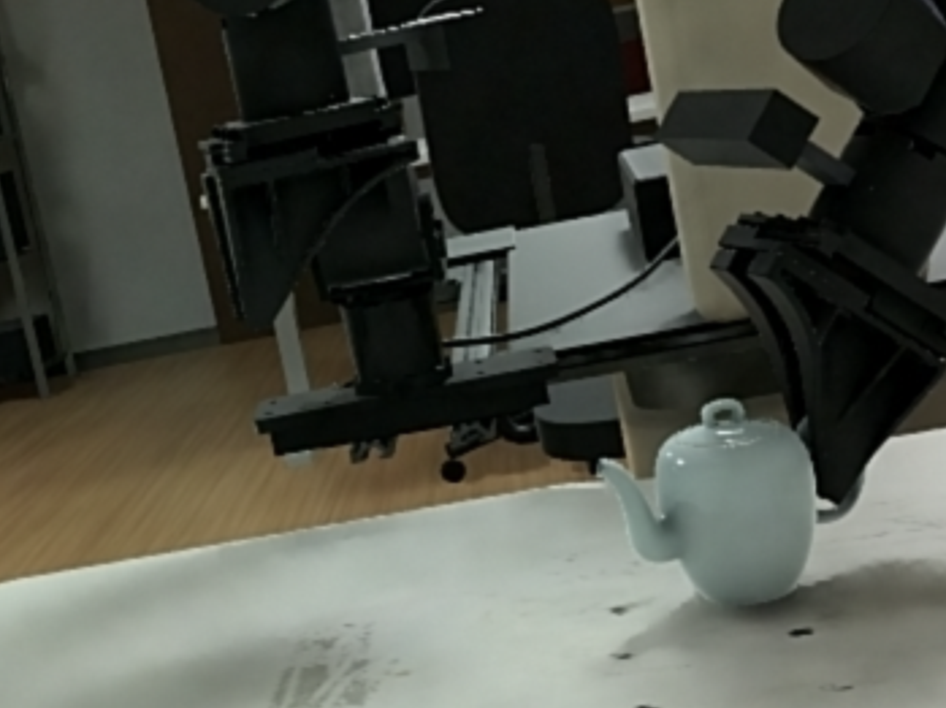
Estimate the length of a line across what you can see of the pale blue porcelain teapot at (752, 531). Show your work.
Physical size ~ 7.6 cm
Opposite edges: (722, 445), (777, 599)
Size in pixels = sqrt((777 - 722)**2 + (599 - 445)**2) = 164 px
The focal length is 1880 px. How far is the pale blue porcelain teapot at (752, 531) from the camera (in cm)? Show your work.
Distance = focal length * physical size / size in pixels = 1880 * 7.6 / 164 = 87.1 cm
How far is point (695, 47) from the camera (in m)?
1.283
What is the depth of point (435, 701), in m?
0.815
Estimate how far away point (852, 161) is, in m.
0.846
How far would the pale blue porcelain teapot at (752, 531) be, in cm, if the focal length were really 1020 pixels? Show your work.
Distance = focal length * physical size / size in pixels = 1020 * 7.6 / 164 = 47.3 cm
